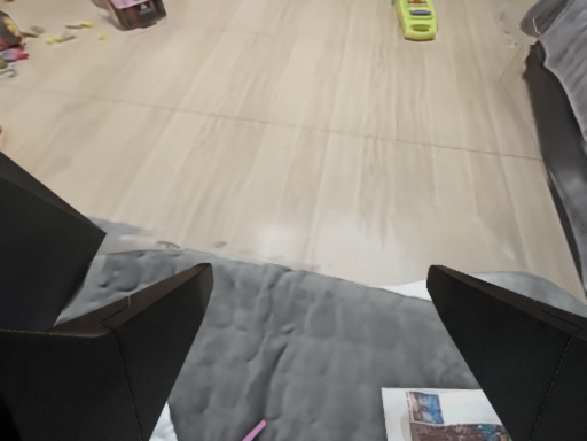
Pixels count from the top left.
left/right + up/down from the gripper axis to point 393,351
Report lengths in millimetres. 118 millimetres right, 219 millimetres down
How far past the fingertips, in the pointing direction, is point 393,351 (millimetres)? 187 millimetres
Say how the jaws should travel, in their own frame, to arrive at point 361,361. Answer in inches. 2.9 inches right, 8.8 inches down, 6.9 inches forward
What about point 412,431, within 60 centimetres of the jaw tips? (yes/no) yes
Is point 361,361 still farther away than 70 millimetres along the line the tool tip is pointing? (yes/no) yes
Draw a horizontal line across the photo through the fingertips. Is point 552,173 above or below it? above
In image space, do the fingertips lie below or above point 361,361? above
